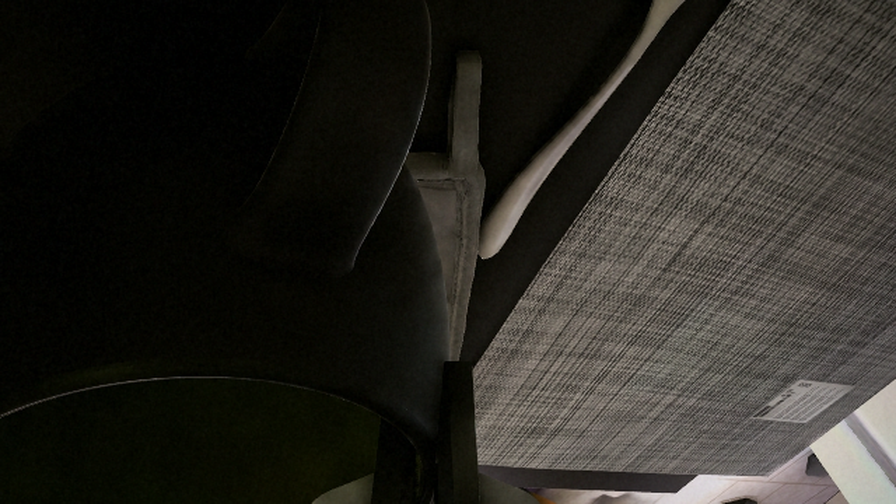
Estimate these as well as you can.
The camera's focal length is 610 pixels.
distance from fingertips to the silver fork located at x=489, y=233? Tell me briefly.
Estimated at 133 mm.

